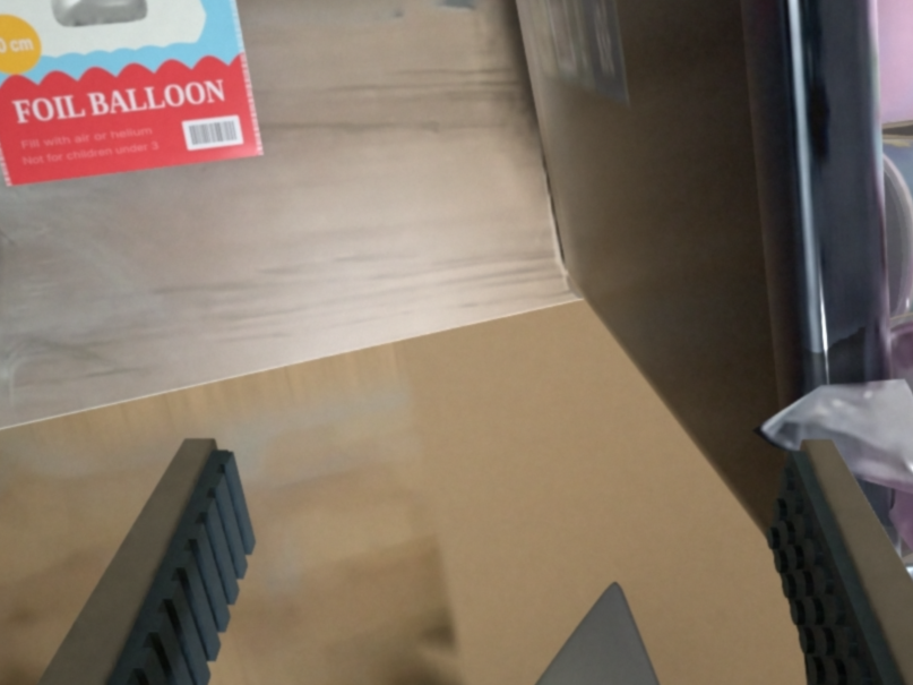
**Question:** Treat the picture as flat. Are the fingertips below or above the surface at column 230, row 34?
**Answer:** Below

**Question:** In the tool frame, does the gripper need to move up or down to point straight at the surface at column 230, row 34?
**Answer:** down

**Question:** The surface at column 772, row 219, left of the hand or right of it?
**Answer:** right

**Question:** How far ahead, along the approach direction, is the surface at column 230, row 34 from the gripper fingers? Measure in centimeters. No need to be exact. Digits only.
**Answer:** 31

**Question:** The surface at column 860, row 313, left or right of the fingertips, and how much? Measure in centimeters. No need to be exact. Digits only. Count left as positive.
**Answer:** -9

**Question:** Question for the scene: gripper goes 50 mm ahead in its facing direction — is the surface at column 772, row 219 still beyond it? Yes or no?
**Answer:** Yes

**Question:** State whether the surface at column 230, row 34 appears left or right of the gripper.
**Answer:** left

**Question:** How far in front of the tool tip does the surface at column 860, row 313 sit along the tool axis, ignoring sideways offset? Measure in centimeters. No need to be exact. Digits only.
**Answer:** 7

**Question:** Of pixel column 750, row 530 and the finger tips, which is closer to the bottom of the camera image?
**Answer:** Pixel column 750, row 530

